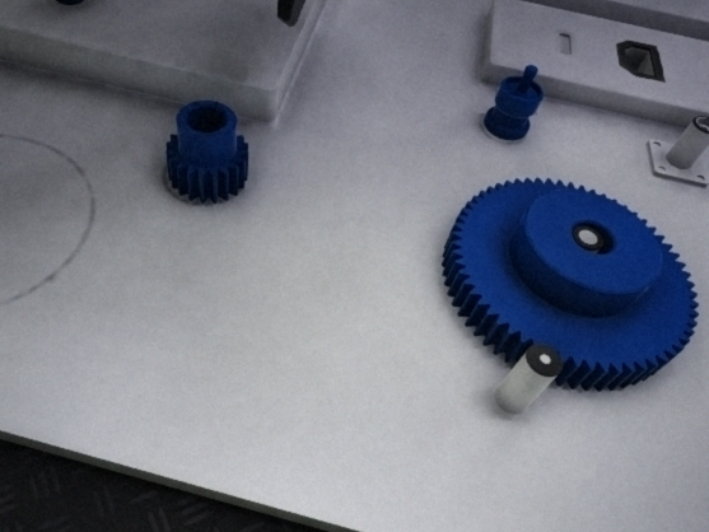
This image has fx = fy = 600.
**Looking at the picture, what's the actual width of the blue stepped cylinder near x=509, y=94? Use millimetres.**
about 13 millimetres

**So how long's the blue stepped cylinder near x=509, y=94? Use millimetres.**
about 24 millimetres

